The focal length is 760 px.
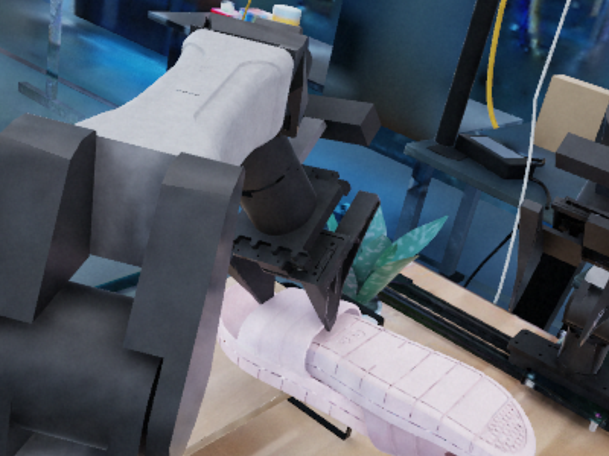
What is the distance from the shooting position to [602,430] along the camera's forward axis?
106.0cm

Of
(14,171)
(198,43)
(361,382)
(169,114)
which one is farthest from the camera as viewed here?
(361,382)

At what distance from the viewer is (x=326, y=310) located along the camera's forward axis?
2.038 feet

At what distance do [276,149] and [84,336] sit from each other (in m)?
0.283

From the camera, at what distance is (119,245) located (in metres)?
0.323

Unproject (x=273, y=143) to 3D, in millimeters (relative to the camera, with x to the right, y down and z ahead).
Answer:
(-22, -60, 541)

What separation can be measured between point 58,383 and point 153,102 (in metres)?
0.131

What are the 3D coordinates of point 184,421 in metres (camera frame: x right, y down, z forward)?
(-0.048, 0.078, 0.305)

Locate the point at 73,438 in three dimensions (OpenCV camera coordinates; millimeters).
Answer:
(-90, 82, 297)

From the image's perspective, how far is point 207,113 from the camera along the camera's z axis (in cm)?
34.8

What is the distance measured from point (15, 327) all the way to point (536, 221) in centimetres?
55.8

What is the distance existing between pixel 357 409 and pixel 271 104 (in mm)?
284

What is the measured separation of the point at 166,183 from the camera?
27.9cm

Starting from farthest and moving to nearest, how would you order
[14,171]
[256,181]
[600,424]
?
[600,424] → [256,181] → [14,171]

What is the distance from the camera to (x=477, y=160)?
5.178 ft

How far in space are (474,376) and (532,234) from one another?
0.186 meters

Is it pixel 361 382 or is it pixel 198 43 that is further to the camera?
pixel 361 382

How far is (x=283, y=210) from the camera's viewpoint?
0.582m

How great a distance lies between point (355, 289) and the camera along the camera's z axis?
1063mm

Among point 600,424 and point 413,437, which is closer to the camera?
point 413,437

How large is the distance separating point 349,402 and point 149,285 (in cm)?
36.8

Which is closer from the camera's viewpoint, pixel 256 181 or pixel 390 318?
pixel 256 181

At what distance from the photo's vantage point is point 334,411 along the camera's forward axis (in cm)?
62.5
